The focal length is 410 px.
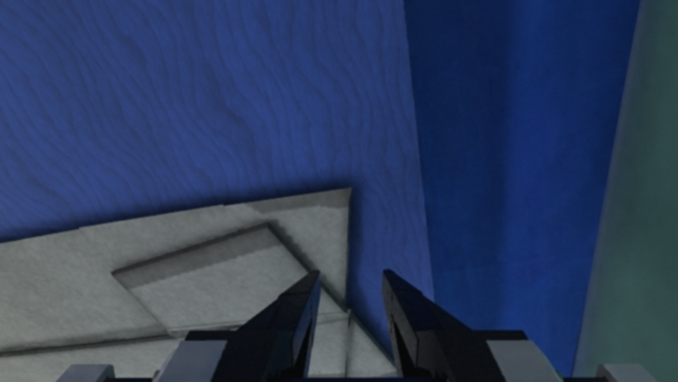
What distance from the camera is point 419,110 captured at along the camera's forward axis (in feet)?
0.82

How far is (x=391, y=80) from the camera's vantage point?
16.3 centimetres

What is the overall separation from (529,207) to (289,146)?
19.9cm

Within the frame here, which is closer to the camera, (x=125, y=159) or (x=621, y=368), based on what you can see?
(x=621, y=368)

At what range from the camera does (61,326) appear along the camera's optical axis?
0.26 metres

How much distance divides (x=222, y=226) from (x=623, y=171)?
191 mm

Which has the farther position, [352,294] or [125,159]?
[352,294]

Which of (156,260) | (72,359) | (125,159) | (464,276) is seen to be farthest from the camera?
(464,276)

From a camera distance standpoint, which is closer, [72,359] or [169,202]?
[169,202]

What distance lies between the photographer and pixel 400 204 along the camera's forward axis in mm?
204

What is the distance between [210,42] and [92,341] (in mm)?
234

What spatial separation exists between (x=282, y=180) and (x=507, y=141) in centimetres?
15.3

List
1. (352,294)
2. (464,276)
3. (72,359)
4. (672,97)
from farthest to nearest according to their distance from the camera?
(464,276)
(72,359)
(352,294)
(672,97)

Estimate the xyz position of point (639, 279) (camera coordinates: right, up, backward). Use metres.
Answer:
(0.145, -0.042, -0.195)

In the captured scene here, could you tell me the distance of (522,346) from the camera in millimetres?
102

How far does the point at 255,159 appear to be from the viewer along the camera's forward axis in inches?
7.44

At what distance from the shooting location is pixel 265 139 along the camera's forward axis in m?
0.18

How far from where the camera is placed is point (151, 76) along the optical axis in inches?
6.49

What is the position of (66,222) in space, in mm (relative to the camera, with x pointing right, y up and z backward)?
(-144, -16, -217)

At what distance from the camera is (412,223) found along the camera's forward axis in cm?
21.2

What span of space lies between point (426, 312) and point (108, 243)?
6.62 inches

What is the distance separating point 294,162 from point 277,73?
0.144 ft

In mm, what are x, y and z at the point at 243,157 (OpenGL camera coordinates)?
(-44, 16, -188)
